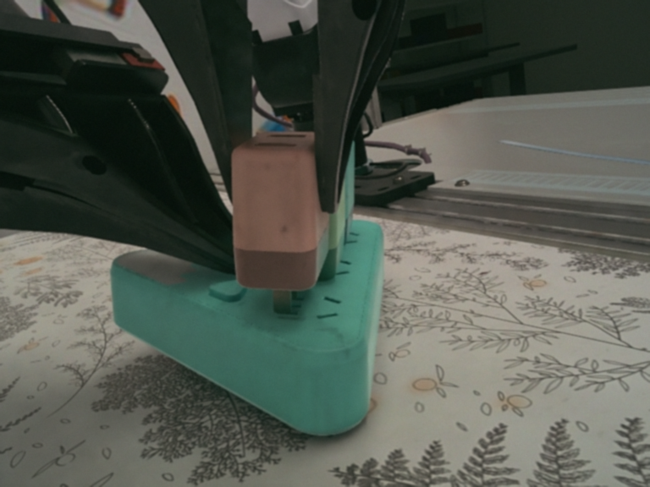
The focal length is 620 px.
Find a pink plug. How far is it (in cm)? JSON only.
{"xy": [283, 259], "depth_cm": 19.5}
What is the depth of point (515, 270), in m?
0.31
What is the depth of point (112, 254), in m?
0.49
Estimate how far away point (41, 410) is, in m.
0.26
